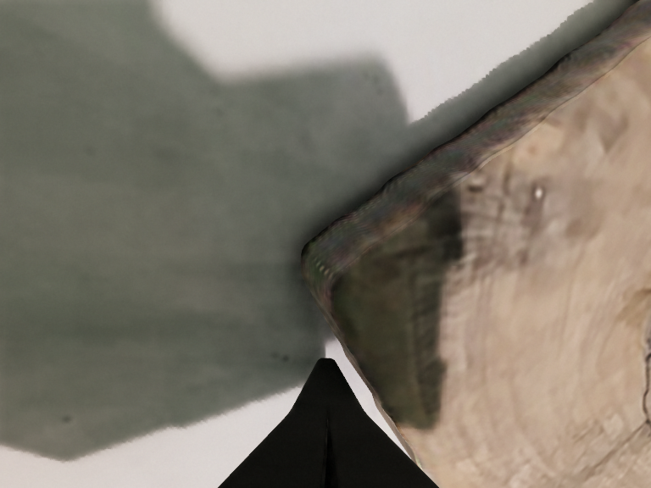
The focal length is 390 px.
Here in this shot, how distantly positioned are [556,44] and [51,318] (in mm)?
155

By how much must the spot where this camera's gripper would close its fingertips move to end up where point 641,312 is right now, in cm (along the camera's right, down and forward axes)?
(9.6, -1.7, 0.6)

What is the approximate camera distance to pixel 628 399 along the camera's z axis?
0.132m

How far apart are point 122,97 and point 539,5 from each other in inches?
4.46

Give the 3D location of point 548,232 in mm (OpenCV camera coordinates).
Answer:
(55, -3, 98)

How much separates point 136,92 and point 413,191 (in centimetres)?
6.6

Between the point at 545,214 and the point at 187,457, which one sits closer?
the point at 545,214

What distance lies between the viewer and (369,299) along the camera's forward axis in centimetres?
8.7

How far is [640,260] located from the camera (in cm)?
11.3

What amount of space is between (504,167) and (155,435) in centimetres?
11.6

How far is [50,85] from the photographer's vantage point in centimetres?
7.9

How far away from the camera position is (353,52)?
9.8 cm

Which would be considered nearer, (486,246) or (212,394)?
(486,246)

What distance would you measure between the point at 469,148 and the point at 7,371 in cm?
12.4

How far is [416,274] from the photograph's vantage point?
0.290ft

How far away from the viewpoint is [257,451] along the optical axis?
64 mm

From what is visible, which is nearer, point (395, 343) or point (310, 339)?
point (395, 343)

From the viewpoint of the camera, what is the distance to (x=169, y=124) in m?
0.089

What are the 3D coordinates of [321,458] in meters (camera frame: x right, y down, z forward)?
(-0.001, 0.034, 0.062)

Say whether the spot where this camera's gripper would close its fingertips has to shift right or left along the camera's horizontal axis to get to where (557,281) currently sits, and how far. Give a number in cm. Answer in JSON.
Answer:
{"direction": "right", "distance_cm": 6.1}

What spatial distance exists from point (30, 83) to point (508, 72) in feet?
0.389

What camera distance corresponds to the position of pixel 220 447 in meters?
0.119

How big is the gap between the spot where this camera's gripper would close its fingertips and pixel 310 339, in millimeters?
11

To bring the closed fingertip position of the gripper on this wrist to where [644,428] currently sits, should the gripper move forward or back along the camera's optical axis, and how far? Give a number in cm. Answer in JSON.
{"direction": "forward", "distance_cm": 2.6}

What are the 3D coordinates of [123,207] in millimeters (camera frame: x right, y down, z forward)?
(-46, -8, 91)
